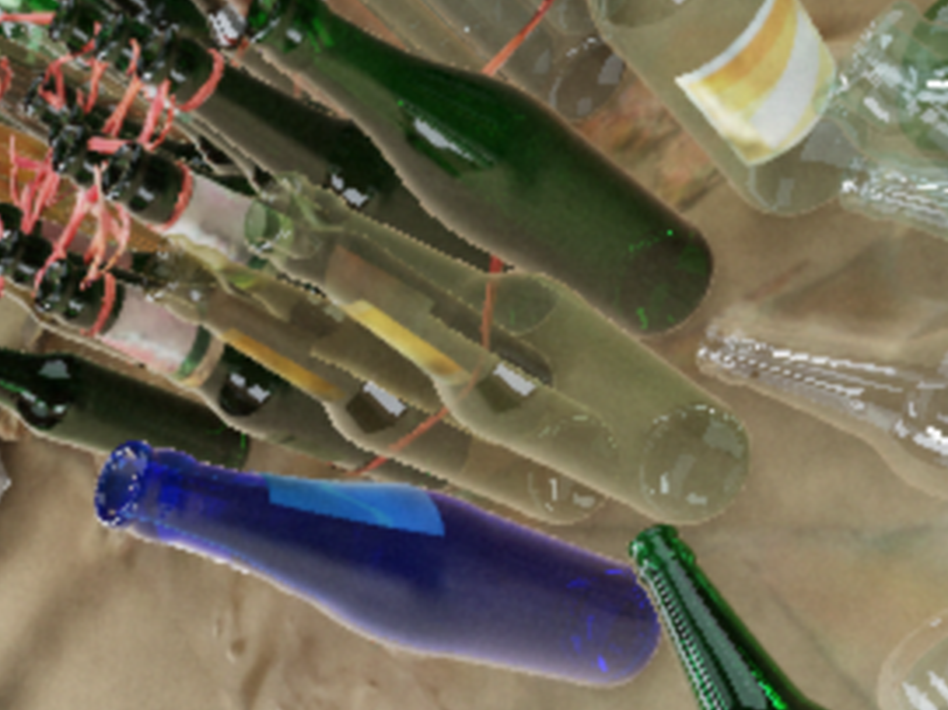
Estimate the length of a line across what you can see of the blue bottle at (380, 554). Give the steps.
True span: about 5.5 cm
Edge pixels: (358, 632), (401, 483)
Apparent span = sqrt((401 - 358)^2 + (632 - 483)^2) = 155 px
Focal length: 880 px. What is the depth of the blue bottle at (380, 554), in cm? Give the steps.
Depth = focal length * true span / apparent span = 880 * 5.5 / 155 = 31.2 cm
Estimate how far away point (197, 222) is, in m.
0.361
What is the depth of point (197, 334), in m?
0.415
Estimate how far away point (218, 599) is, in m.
0.675
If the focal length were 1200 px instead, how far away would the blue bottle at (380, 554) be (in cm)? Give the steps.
Depth = focal length * true span / apparent span = 1200 * 5.5 / 155 = 42.6 cm
